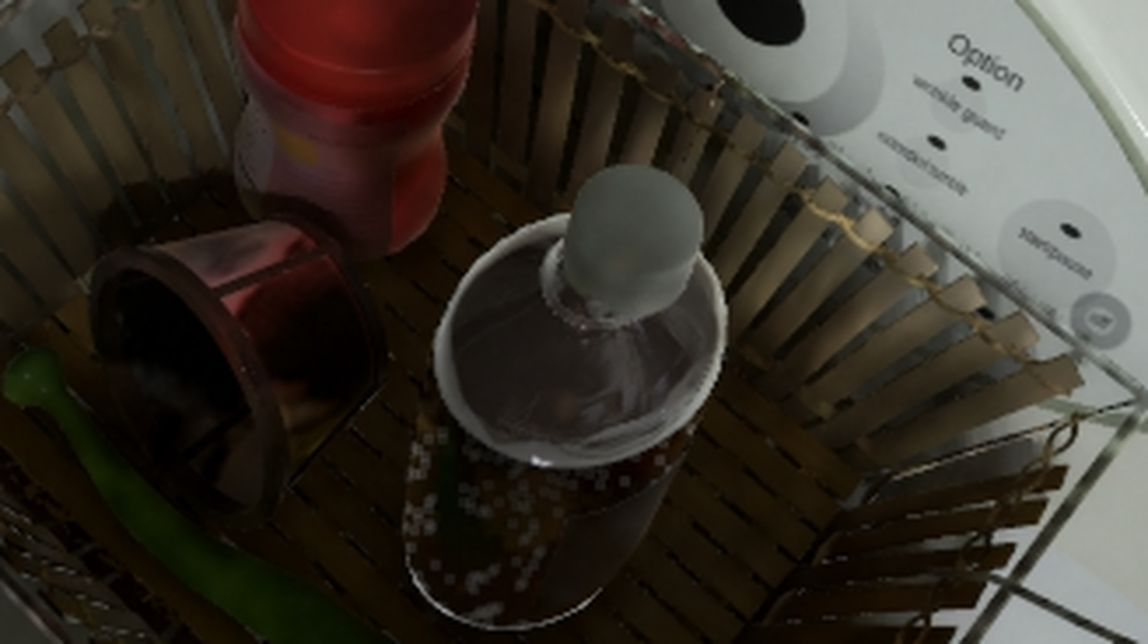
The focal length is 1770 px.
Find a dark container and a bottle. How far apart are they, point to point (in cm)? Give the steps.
Dark container: at (201, 404), depth ~ 54.2 cm
Bottle: at (540, 411), depth ~ 40.3 cm
Gap in the image plane ~ 11.0 cm
Depth gap = 54.2 - 40.3 = 13.9 cm
Distance = sqrt(gap in the image plane**2 + depth gap**2) = sqrt(11.0**2 + 13.9**2) = 17.7 cm
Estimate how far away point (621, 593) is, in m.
0.54
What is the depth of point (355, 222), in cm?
55.6
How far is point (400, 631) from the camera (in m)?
0.52
